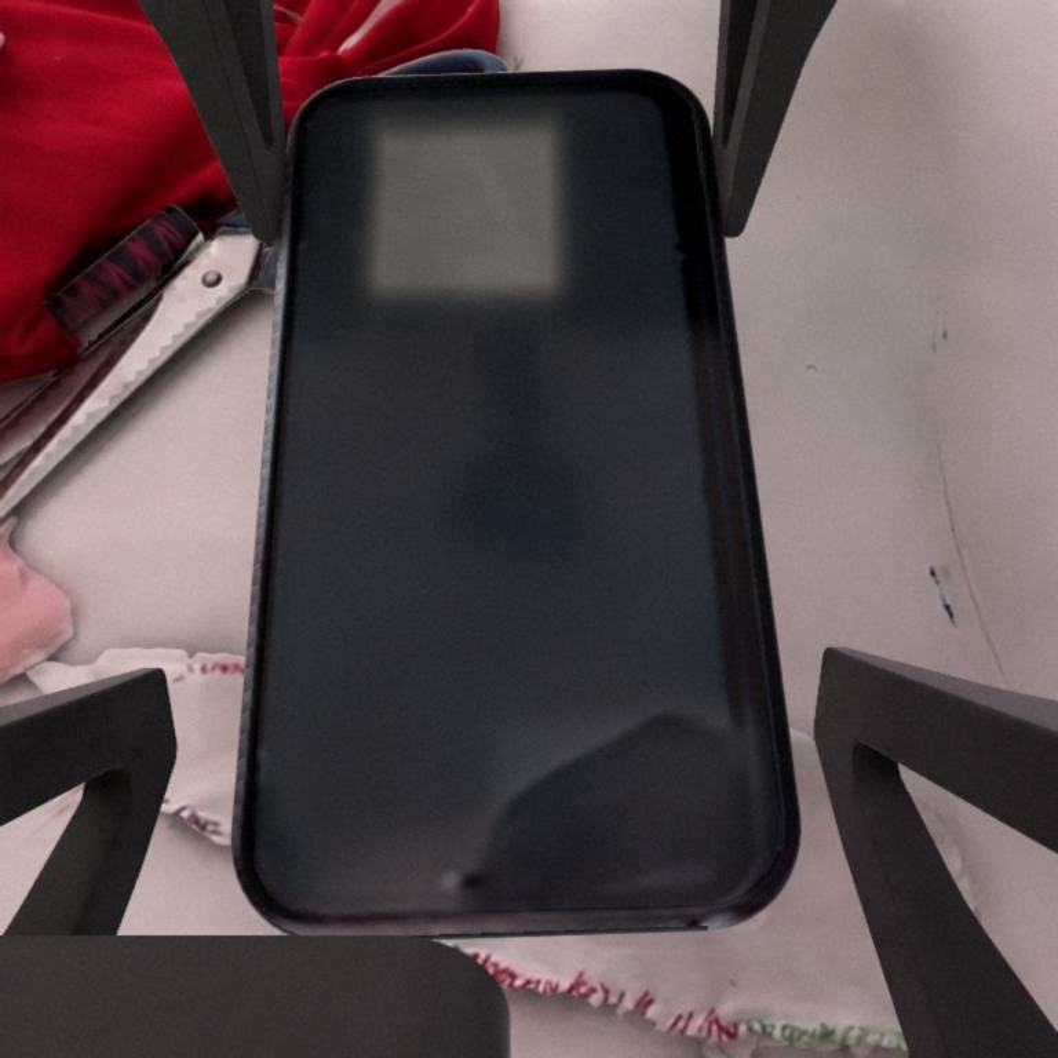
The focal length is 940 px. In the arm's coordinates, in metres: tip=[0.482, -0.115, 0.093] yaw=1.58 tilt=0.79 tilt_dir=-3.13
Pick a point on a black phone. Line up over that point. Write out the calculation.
Black phone: at (582, 645)
Spot straight below the gripper: (497, 717)
Offset right in the picture ~ 0.013 m
Offset up in the picture ~ 0.011 m
Picture right, in the arm's axes = (cos(yaw), sin(yaw)) = (cos(1.58), sin(1.58)) = (-0.009, 1.000)
Picture up, in the arm's axes = (-sin(yaw), cos(yaw)) = (-1.000, -0.009)
Move = offset right * picture right + offset up * picture up = 0.013 * (-0.009, 1.000) + 0.011 * (-1.000, -0.009) = (-0.011, 0.013) m
Target = tip + move = (0.482, -0.115) + (-0.011, 0.013) = (0.471, -0.102) m
Distance to move = sqrt((-0.011)**2 + 0.013**2) = 0.017 m
Lined up before moving (within 0.02 m)? 0.017 < 0.02, so yes
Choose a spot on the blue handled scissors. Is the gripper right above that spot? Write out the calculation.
Blue handled scissors: at (117, 354)
Spot straight below the gripper: (497, 717)
Offset right in the picture ~ -0.125 m
Offset up in the picture ~ 0.136 m
Picture right, in the arm's axes = (cos(yaw), sin(yaw)) = (cos(1.58), sin(1.58)) = (-0.009, 1.000)
Picture up, in the arm's axes = (-sin(yaw), cos(yaw)) = (-1.000, -0.009)
Move = offset right * picture right + offset up * picture up = -0.125 * (-0.009, 1.000) + 0.136 * (-1.000, -0.009) = (-0.135, -0.126) m
Target = tip + move = (0.482, -0.115) + (-0.135, -0.126) = (0.347, -0.241) m
Distance to move = sqrt((-0.135)**2 + (-0.126)**2) = 0.185 m
Lined up (within 0.02 m)? 0.185 >= 0.02, so no
